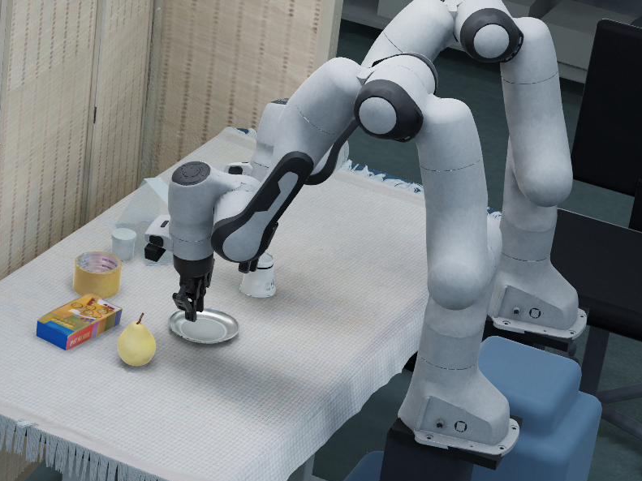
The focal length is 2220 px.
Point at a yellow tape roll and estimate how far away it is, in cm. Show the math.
Location: (106, 279)
Opposite edges: (73, 272), (120, 276)
Size in the image = √((120 − 73)² + (276 − 272)²) = 47 px
Actual size ≈ 9.2 cm
Distance = focal length × actual size / size in the image = 2220 × 9.2 / 47 = 434.6 cm
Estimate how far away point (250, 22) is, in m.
5.162
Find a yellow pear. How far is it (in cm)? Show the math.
Location: (129, 346)
Opposite edges: (128, 325), (144, 364)
Size in the image = √((144 − 128)² + (364 − 325)²) = 42 px
Actual size ≈ 8.1 cm
Distance = focal length × actual size / size in the image = 2220 × 8.1 / 42 = 428.1 cm
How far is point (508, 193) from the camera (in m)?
4.409
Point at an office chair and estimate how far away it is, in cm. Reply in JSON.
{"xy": [639, 122], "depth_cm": 557.0}
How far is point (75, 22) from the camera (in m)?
4.612
